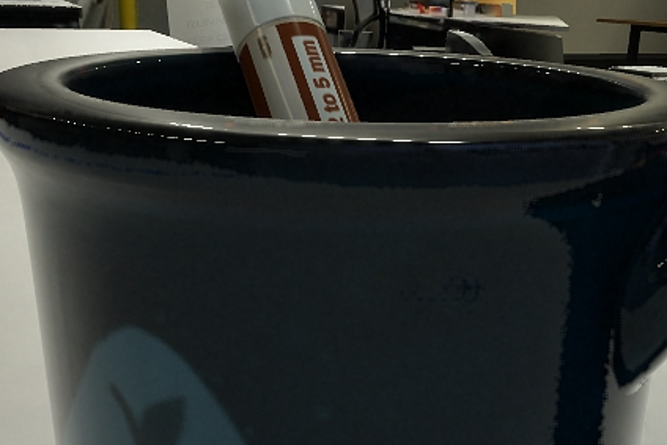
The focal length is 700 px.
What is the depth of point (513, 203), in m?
0.07
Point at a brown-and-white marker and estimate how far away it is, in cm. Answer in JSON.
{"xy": [301, 65], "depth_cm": 12.3}
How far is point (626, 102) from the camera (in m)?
0.11
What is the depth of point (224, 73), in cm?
13.8
